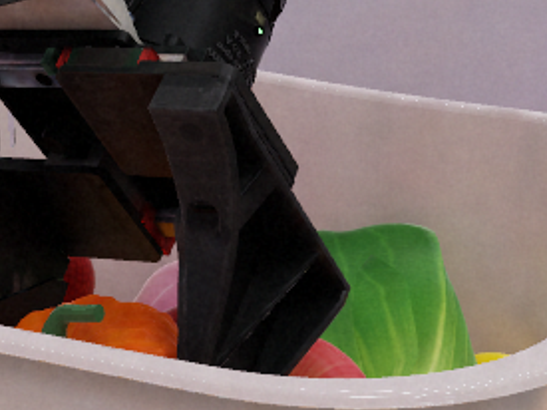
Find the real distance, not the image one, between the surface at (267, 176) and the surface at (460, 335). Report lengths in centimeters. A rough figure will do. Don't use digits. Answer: twenty-one centimetres
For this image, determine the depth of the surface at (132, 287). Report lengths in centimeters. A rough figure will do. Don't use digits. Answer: eighty-four centimetres
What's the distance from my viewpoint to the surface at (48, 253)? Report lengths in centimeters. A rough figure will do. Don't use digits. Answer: sixty-four centimetres
